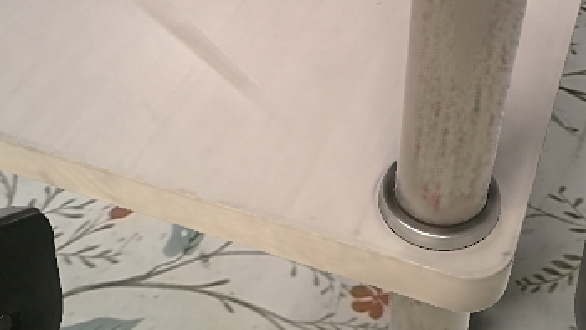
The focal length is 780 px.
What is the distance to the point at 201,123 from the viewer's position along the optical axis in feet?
0.696

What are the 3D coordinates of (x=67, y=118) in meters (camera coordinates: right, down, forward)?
(-0.060, -0.013, 0.216)

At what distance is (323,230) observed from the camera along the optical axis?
18.7cm

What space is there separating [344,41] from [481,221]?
0.078 meters

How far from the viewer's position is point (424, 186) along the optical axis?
17.3 cm

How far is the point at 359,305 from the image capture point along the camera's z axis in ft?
0.811

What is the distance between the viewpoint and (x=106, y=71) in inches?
8.97

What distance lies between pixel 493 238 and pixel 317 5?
0.328 ft

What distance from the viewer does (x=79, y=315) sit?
0.824ft

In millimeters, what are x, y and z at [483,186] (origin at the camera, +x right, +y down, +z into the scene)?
(43, 5, 174)

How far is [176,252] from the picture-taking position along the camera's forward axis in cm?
26.5

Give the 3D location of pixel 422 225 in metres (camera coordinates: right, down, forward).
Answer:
(0.030, 0.014, 0.181)

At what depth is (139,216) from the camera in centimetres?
27.6

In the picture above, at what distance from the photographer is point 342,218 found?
189mm
